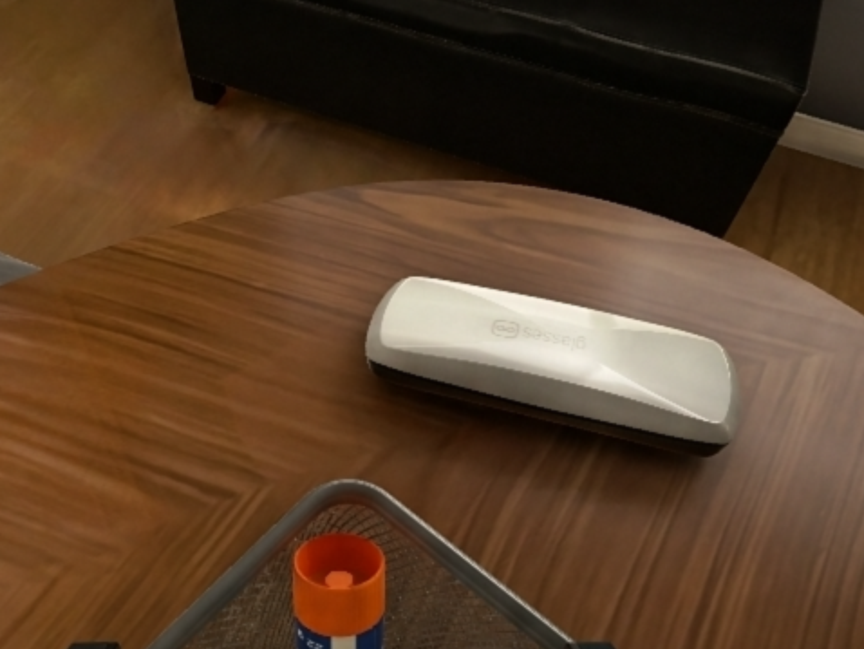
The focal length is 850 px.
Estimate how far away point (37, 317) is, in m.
0.437
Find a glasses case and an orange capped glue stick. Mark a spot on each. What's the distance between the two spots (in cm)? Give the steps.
Glasses case: pixel (490, 358), depth ≈ 36.9 cm
Orange capped glue stick: pixel (349, 604), depth ≈ 23.2 cm
Gap in the image plane ≈ 8.7 cm
Depth gap = 36.9 − 23.2 = 13.7 cm
Distance = √(gap in the image plane² + depth gap²) = √(8.7² + 13.7²) = 16.2 cm
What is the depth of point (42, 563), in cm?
35.1
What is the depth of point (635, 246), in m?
0.457
